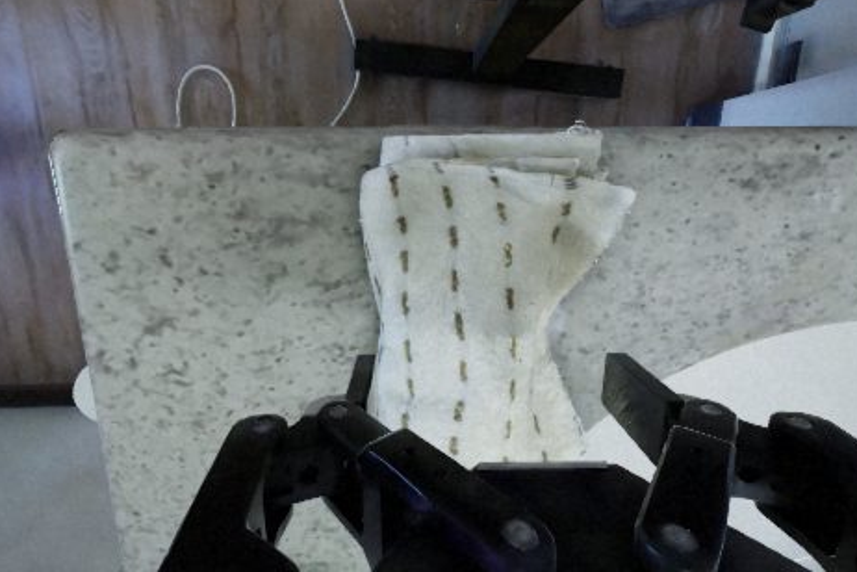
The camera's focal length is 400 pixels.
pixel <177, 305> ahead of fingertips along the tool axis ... 4 cm
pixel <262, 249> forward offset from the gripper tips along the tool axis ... 4 cm
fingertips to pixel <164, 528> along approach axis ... 4 cm
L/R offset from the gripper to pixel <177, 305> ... Left 15 cm
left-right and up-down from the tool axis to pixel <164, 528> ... Left 17 cm, then down 12 cm
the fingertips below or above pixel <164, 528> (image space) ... Above
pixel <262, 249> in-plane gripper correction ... Left 10 cm, then up 4 cm
